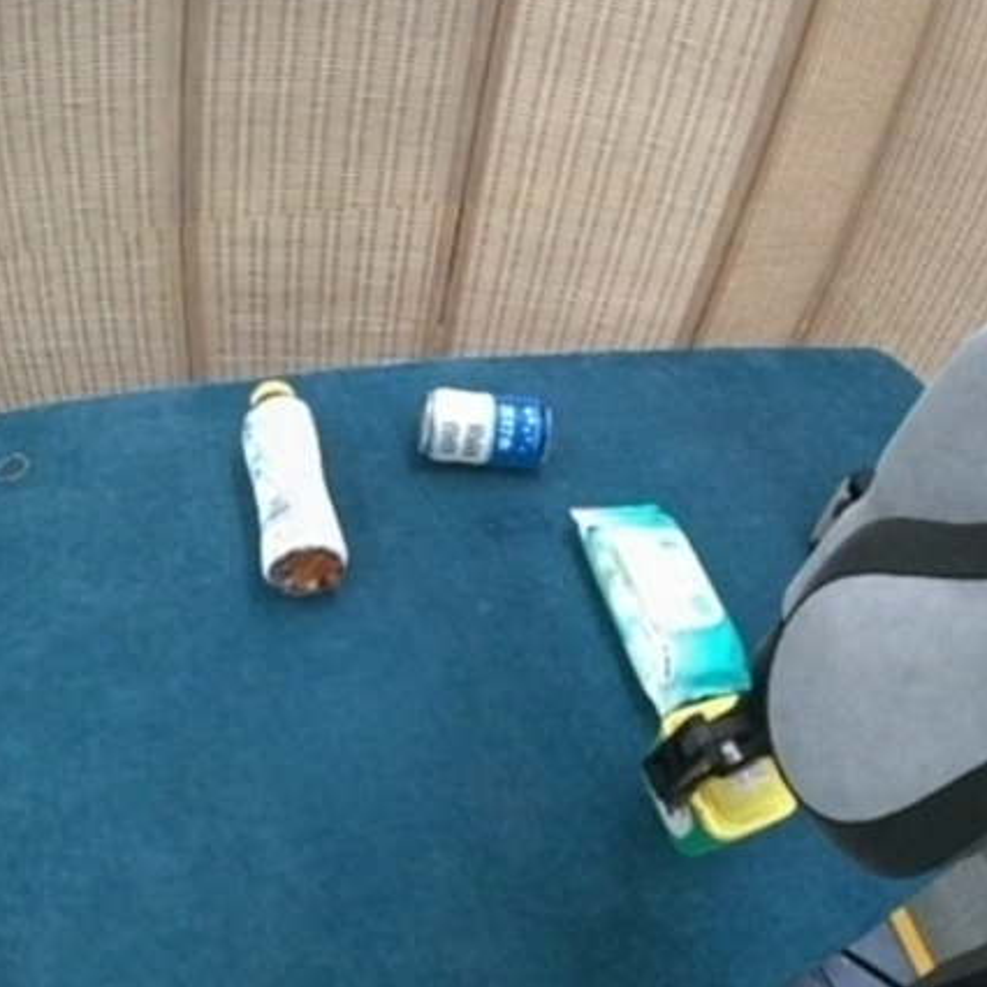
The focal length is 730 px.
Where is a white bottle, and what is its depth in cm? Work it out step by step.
Pixel: (272, 443)
Edge pixels: (257, 498), (323, 487)
Size in the image = √((323 − 257)² + (498 − 487)²) = 67 px
True size ≈ 5.5 cm
Depth = focal length × true size ÷ size in the image = 730 × 5.5 ÷ 67 = 59.9 cm
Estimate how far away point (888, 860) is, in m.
0.15
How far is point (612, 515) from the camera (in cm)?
66.7
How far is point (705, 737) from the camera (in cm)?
34.5
